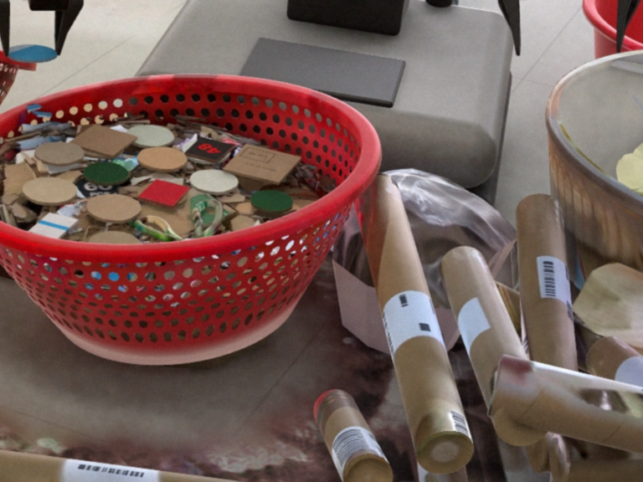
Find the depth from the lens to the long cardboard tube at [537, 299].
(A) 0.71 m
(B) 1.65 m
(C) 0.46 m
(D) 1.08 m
(B) 1.65 m
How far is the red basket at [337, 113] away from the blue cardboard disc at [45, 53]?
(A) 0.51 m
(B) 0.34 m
(B) 0.34 m
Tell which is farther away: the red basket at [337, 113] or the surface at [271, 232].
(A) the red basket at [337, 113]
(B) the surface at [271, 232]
(A) the red basket at [337, 113]
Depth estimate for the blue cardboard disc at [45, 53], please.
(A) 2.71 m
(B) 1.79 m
(B) 1.79 m
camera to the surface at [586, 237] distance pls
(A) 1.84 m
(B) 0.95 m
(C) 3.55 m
(A) 1.84 m
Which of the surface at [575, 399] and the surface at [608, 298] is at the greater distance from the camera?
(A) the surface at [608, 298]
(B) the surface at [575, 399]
(A) the surface at [608, 298]
